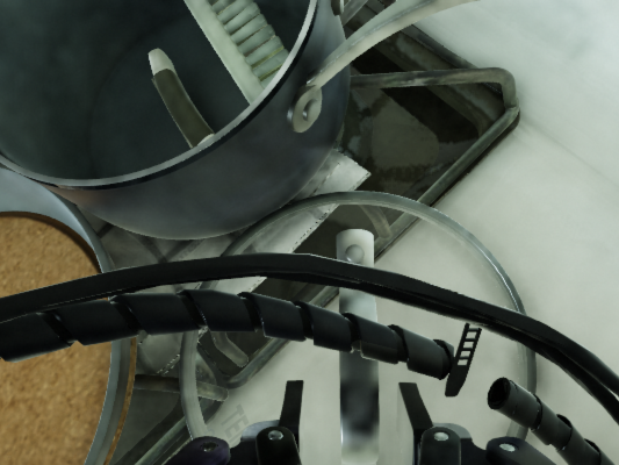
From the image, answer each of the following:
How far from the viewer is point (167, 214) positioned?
0.230 meters

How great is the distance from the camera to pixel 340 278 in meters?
0.133

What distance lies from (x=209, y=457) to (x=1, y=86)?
8.12 inches

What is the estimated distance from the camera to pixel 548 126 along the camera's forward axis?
0.294 meters

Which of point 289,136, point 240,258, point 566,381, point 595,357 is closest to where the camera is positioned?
point 240,258

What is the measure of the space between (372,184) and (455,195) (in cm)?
5.7

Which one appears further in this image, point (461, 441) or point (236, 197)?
point (236, 197)

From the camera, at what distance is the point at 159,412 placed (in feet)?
1.049

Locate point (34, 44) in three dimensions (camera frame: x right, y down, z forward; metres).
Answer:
(-0.141, -0.096, 0.282)

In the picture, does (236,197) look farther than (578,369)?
Yes

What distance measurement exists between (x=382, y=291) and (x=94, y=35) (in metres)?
0.258

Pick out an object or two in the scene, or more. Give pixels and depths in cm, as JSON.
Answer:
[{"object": "grate", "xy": [151, 459], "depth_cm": 28.1}]

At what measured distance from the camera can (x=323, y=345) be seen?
0.513ft

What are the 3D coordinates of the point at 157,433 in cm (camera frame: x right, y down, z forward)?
(-8.7, 11.4, 31.2)

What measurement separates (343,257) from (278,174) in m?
0.048

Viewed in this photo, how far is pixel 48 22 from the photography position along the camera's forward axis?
286mm

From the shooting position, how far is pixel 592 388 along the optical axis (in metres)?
0.154

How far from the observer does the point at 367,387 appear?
208 millimetres
